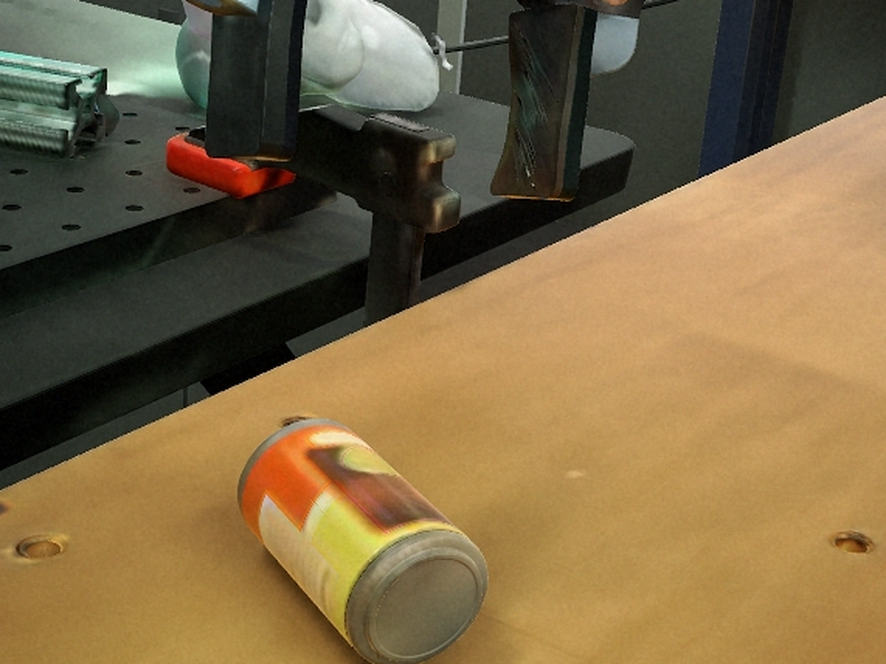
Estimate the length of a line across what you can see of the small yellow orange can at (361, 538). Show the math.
Actual size: about 2.8 cm
Edges: (307, 593), (414, 487)
Apparent size = sqrt((414 - 307)^2 + (593 - 487)^2) = 151 px
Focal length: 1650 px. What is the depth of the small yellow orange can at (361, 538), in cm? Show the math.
Depth = focal length * actual size / apparent size = 1650 * 2.8 / 151 = 30.6 cm
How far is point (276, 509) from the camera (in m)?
0.314
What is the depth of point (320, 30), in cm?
63.8
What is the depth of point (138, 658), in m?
0.298
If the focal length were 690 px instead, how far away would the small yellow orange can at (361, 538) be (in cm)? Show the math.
Depth = focal length * actual size / apparent size = 690 * 2.8 / 151 = 12.8 cm
